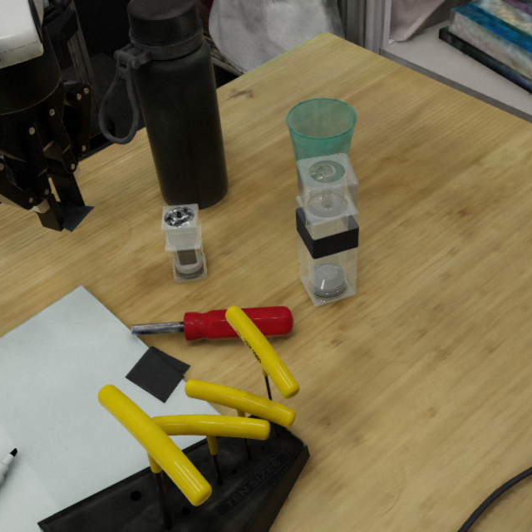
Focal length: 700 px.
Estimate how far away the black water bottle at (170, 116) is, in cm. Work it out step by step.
Physical size ≈ 12.7 cm
Edges: (99, 127), (219, 110)
Size in the image = √((219 − 99)² + (127 − 110)²) = 121 px
Depth = focal length × physical size ÷ size in the image = 700 × 12.7 ÷ 121 = 73.5 cm
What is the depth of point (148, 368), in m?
0.66
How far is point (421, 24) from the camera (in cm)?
112.6
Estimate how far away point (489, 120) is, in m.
0.89
